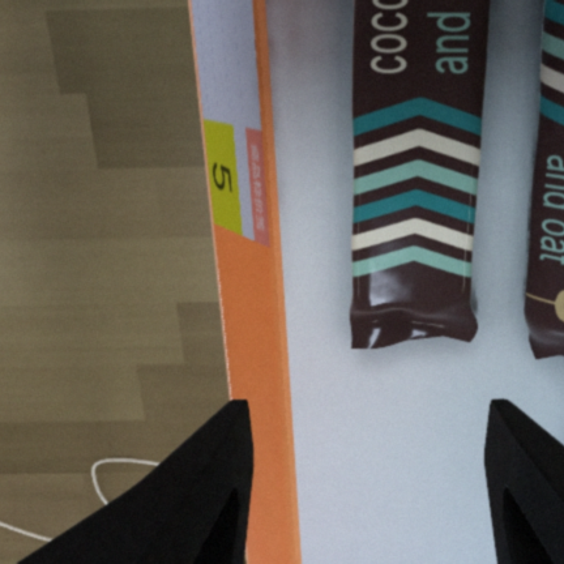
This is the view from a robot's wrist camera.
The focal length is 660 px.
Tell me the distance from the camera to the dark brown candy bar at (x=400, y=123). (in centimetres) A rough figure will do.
about 17 centimeters
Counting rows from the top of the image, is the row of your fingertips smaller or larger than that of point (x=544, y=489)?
smaller
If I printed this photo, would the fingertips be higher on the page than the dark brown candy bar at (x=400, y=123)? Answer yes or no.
no
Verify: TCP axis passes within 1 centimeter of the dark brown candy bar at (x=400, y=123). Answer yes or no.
no
